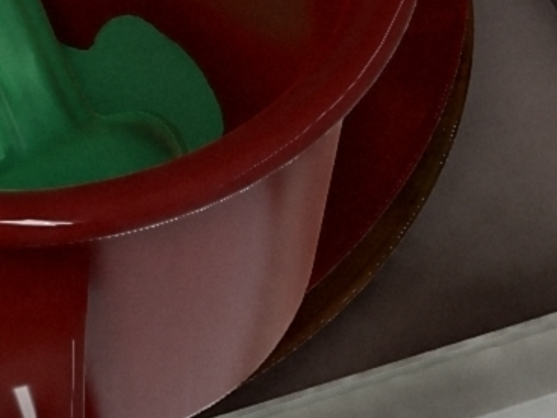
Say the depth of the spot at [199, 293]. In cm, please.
15 cm
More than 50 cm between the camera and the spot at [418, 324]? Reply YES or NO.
NO
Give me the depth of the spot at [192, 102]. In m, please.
0.21 m
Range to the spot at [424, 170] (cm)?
28 cm
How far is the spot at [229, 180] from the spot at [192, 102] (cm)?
9 cm
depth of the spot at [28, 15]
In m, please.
0.18 m
